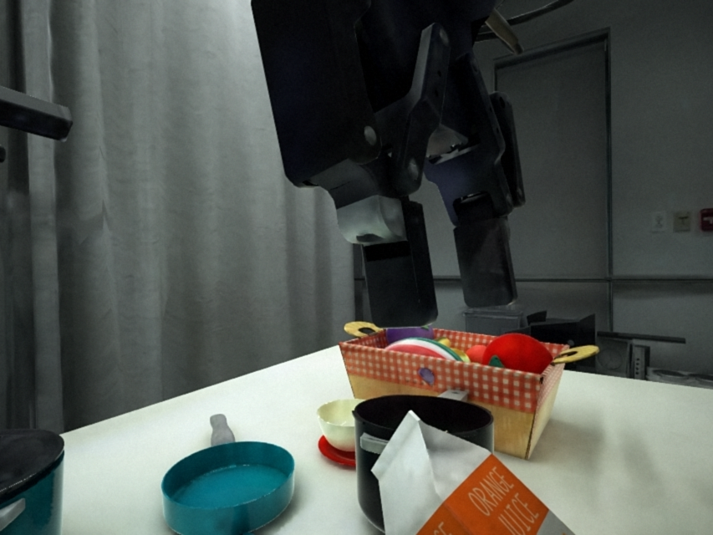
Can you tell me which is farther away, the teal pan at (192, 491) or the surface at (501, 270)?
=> the teal pan at (192, 491)
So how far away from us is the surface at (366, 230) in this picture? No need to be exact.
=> 11 centimetres
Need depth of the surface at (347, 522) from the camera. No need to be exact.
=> 30 centimetres
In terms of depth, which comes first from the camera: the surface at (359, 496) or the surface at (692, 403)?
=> the surface at (359, 496)
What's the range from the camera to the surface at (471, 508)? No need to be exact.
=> 13 centimetres
